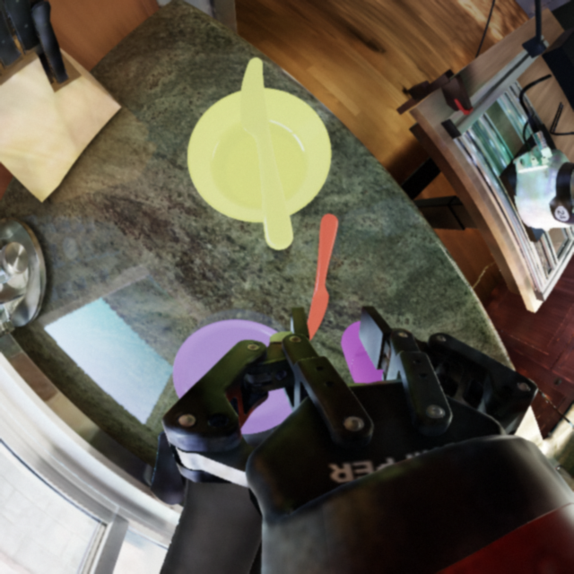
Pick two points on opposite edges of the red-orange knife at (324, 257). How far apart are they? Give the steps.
Physical size ≈ 16.0 cm
Edge pixels: (315, 332), (330, 214)
Size in pixels = √((330 - 315)² + (332 - 214)²) = 119 px
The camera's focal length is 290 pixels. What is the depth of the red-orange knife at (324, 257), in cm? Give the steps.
Depth = focal length · physical size / size in pixels = 290 · 16.0 / 119 = 39.0 cm
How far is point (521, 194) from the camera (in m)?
0.426
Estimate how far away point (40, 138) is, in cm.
21.3
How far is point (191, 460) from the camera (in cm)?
7.4
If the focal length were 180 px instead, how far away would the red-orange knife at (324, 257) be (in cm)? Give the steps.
Depth = focal length · physical size / size in pixels = 180 · 16.0 / 119 = 24.2 cm
